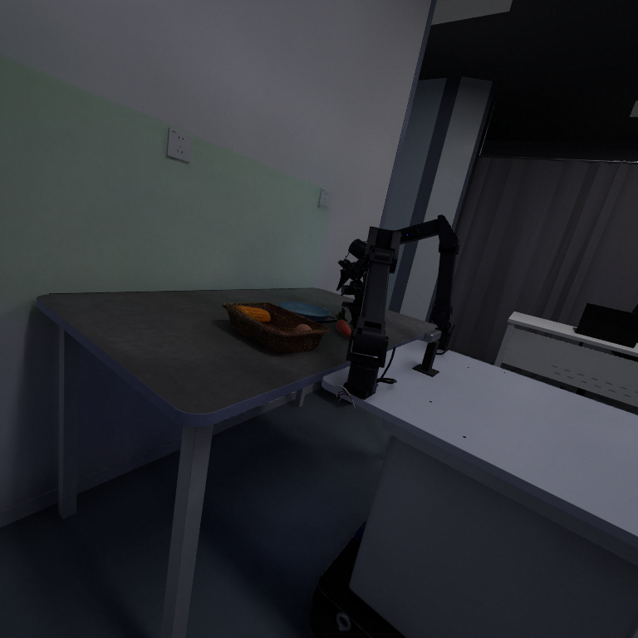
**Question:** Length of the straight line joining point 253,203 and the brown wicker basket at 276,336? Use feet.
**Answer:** approximately 2.8 feet

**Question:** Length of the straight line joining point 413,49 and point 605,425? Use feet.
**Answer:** approximately 7.7 feet

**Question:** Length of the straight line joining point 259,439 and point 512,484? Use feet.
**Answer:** approximately 4.6 feet

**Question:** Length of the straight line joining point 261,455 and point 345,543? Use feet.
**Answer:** approximately 1.8 feet

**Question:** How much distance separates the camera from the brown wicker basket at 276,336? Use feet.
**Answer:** approximately 2.8 feet

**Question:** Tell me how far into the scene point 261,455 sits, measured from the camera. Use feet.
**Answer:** approximately 5.3 feet

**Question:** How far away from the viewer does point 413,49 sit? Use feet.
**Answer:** approximately 6.9 feet

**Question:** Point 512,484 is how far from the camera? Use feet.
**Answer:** approximately 1.8 feet

